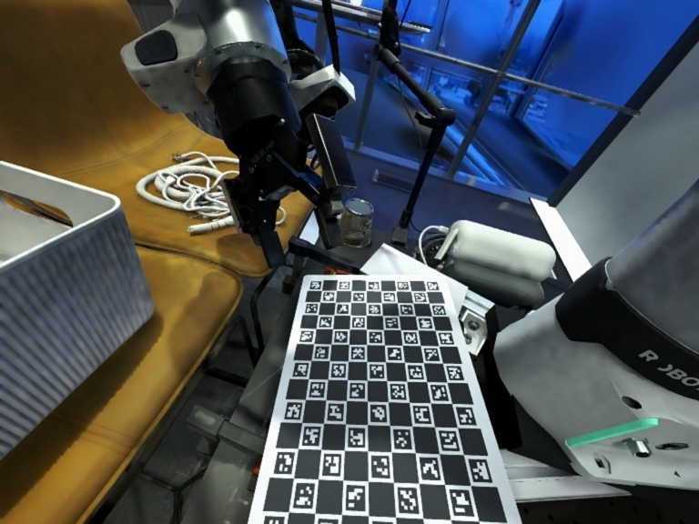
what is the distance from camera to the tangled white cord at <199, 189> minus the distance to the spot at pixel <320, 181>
310 mm
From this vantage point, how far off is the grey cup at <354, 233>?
493 mm
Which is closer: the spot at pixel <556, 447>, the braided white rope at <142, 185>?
the spot at pixel <556, 447>
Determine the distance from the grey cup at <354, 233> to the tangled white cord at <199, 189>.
336 mm
